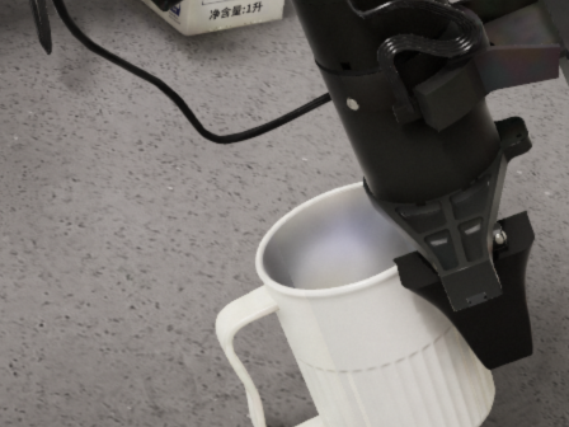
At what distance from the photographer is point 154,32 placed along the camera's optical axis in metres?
1.22

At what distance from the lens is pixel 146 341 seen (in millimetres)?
956

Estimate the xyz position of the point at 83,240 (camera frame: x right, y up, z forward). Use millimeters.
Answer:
(-98, -13, 1019)

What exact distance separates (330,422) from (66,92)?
329mm

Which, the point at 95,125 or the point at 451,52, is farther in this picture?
the point at 95,125

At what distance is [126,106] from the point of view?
44.78 inches

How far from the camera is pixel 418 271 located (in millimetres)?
817

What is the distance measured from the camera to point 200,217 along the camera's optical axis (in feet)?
3.45

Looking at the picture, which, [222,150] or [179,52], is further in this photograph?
[179,52]

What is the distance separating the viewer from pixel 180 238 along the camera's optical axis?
1.03 meters

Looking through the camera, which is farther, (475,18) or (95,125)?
(95,125)

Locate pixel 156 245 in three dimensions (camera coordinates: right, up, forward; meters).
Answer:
(-0.063, -0.016, 1.024)

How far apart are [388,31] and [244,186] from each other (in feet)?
1.02

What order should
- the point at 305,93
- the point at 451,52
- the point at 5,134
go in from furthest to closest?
the point at 305,93, the point at 5,134, the point at 451,52

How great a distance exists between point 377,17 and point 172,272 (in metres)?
0.26

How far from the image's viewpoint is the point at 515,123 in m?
0.85

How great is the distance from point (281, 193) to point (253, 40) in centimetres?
17.1

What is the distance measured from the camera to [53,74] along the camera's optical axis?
45.50 inches

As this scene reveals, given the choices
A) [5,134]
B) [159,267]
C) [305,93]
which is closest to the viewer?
[159,267]

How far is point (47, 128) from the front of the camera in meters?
1.10

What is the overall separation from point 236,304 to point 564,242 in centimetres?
27.3

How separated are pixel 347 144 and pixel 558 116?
140 millimetres

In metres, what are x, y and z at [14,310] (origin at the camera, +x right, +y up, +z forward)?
(-0.124, -0.045, 0.961)
